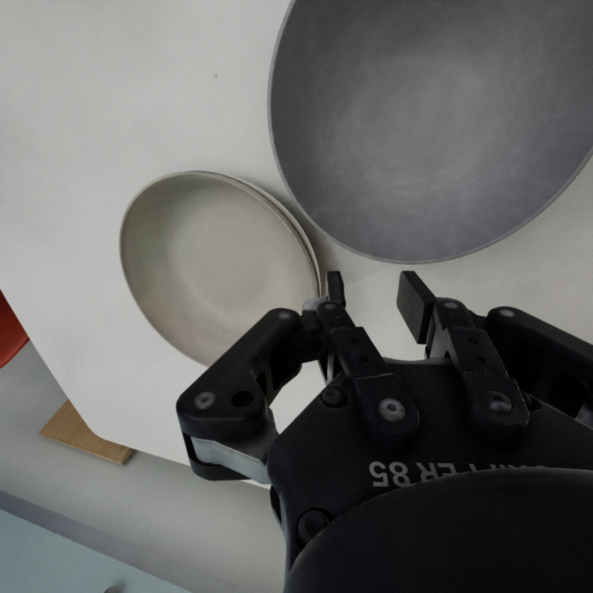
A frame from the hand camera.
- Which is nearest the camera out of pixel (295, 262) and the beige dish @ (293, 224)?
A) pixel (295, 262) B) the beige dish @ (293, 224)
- B) the beige dish @ (293, 224)
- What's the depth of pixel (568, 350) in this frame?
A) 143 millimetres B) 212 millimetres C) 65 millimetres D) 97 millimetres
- D) 97 millimetres
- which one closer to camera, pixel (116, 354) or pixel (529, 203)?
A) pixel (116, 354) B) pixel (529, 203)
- B) pixel (529, 203)
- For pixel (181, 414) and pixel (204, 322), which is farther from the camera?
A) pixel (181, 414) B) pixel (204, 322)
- B) pixel (204, 322)
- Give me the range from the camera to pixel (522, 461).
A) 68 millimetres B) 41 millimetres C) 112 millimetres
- A) 68 millimetres
